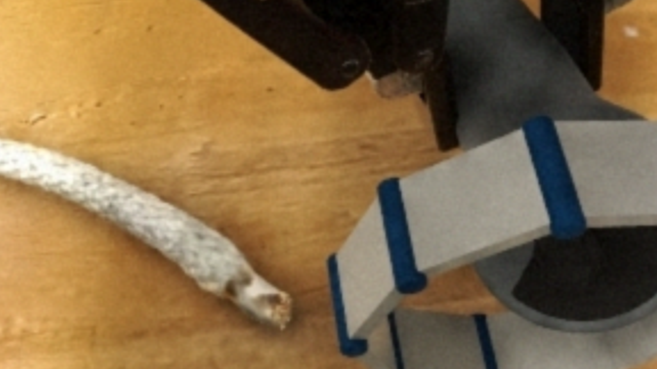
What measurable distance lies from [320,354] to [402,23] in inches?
6.74

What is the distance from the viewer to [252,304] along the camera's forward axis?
33.8cm

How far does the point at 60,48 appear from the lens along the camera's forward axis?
42.2 cm

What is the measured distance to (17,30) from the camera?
0.431m

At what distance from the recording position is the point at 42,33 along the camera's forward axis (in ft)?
1.404

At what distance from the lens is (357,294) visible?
0.619 ft

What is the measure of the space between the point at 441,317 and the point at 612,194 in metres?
0.081

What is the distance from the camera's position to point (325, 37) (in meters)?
0.198

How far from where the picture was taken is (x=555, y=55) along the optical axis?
0.235 m

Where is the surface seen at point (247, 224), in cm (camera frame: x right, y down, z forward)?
(-3.3, 1.6, 37.0)

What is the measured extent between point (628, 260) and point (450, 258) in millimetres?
63

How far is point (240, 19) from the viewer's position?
0.186m

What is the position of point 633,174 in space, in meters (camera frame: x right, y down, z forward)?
(0.053, -0.002, 0.165)
